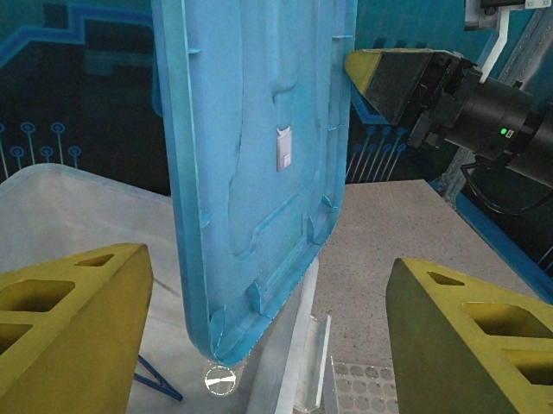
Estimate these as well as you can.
[request] Let me check the distance from the blue tweezers at (142, 379) to the blue plastic bin lid at (238, 117). (in cm)
[reply] 36.6
[request] What distance separates point (327, 309) from point (319, 297)? (in cm)
[reply] 2.3
[request] I'd like to know the distance between point (9, 254) and point (371, 291). (in cm)
[reply] 48.7
[request] Point (363, 28) from point (296, 240), distance? (in cm)
[reply] 47.1
[request] What's the front-to-back distance from point (296, 240) to the blue tweezers at (142, 379), relative to the camera? (in cm)
[reply] 12.9
